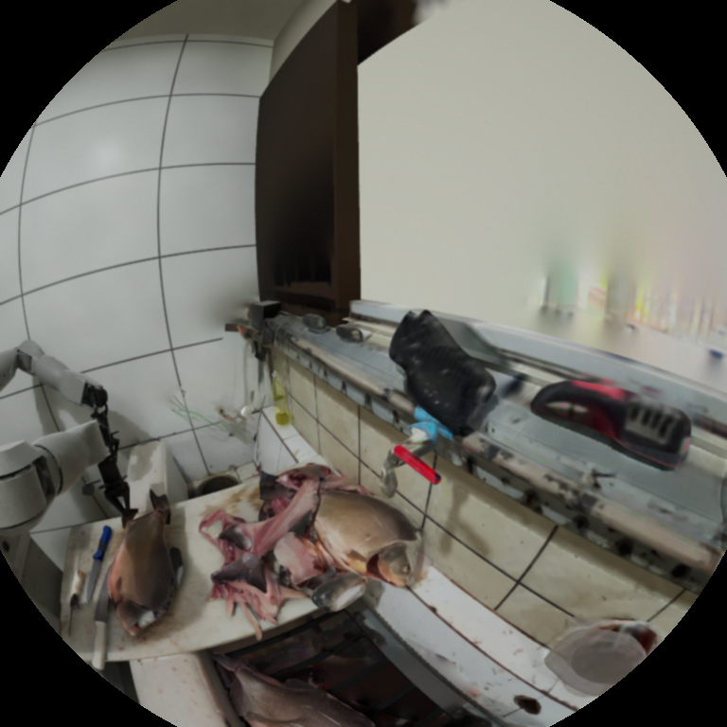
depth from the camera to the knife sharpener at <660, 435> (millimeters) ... 143
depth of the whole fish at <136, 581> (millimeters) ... 341
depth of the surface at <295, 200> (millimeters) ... 687
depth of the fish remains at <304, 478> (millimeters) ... 784
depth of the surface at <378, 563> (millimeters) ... 469
